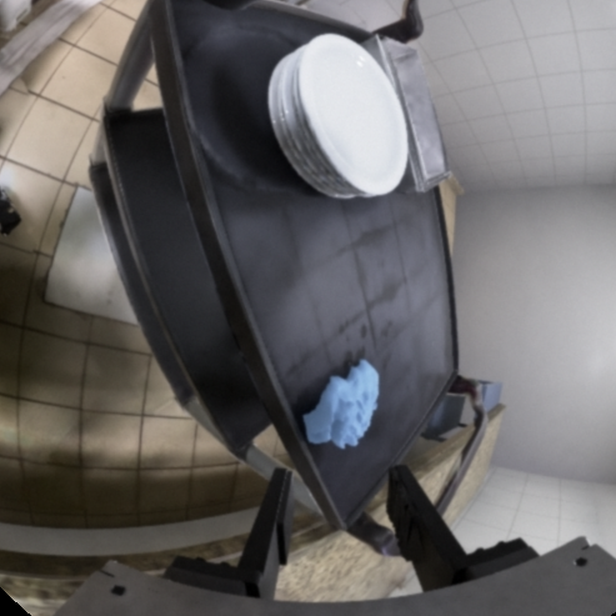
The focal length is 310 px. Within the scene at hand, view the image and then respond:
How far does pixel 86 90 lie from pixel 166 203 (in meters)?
0.764

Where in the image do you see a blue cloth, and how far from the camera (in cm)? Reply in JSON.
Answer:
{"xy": [350, 410], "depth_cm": 36.3}

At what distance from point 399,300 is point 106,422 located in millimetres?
1094

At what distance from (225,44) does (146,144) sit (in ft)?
1.163

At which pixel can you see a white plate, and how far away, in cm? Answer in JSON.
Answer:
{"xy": [372, 129], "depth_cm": 33.1}

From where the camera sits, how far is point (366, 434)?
484 mm

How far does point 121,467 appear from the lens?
38.01 inches

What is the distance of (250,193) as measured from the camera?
29.0cm

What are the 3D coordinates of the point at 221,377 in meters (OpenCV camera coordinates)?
(-0.199, 0.164, 0.685)

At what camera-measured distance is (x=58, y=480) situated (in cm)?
77.1

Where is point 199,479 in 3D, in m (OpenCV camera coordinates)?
(-0.502, 0.799, 1.219)

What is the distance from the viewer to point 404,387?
1.827 feet

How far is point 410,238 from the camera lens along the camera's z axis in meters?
0.521

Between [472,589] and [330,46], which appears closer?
[472,589]

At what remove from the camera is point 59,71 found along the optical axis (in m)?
0.595

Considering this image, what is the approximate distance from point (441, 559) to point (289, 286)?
0.296 m

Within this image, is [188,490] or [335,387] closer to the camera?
[335,387]

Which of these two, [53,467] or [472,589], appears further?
[53,467]

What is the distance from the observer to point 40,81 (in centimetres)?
56.0
